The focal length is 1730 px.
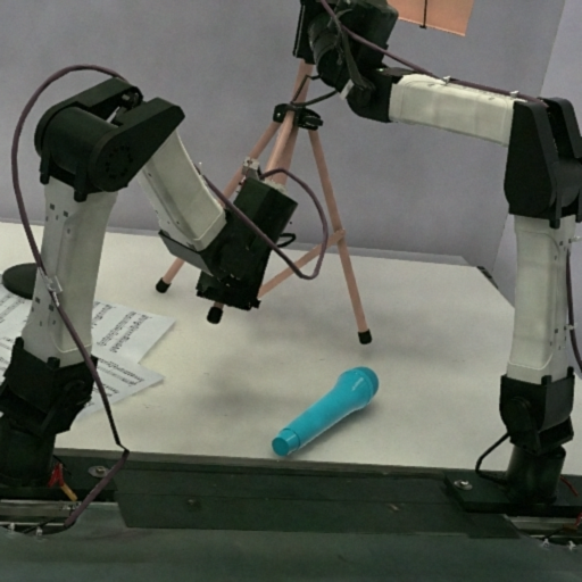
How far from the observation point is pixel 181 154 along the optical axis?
1808 millimetres

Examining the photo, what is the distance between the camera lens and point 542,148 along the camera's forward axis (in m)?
1.921

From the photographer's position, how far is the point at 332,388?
225.7 cm

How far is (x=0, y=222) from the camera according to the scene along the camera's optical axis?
8.439 ft

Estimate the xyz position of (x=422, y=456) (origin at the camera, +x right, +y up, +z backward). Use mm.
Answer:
(161, -203, -2122)

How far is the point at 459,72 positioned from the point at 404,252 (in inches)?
12.22

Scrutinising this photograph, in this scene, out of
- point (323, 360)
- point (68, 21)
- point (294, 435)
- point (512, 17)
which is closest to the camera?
point (294, 435)

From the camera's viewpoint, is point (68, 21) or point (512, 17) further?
point (512, 17)

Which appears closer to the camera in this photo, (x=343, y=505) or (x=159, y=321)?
(x=343, y=505)

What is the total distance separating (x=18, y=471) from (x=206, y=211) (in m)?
0.342

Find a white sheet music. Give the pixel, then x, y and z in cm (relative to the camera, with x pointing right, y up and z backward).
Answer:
[114, 333], at (-23.3, -5.6, -227.2)

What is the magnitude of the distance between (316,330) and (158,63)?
48.2 cm

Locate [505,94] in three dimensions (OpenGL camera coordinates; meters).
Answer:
(0.247, 0.226, -1.988)

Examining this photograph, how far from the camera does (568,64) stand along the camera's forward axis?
2.687 meters

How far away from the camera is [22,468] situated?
181.3 centimetres

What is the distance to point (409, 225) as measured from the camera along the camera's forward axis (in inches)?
110.93

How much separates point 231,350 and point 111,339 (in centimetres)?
16.3

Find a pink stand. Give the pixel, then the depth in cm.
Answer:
[312, 121], 227.8 cm

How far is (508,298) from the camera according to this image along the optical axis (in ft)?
9.237

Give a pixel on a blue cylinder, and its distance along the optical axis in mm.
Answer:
(360, 385), 2176 mm
